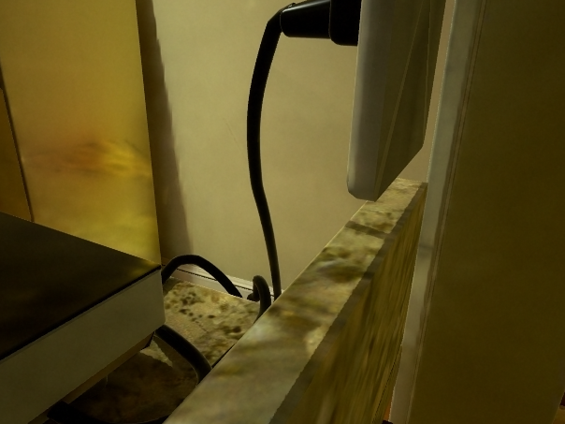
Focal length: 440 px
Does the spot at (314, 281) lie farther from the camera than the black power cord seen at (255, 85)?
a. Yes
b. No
b
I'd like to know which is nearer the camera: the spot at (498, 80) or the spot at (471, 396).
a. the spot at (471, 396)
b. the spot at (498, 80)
b
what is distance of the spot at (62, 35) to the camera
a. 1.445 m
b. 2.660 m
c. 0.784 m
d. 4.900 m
a
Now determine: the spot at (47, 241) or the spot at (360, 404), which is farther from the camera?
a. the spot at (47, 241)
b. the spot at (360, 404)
a
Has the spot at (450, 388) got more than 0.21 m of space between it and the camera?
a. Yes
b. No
a
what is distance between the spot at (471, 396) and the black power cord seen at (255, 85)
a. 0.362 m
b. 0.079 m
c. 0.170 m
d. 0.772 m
a
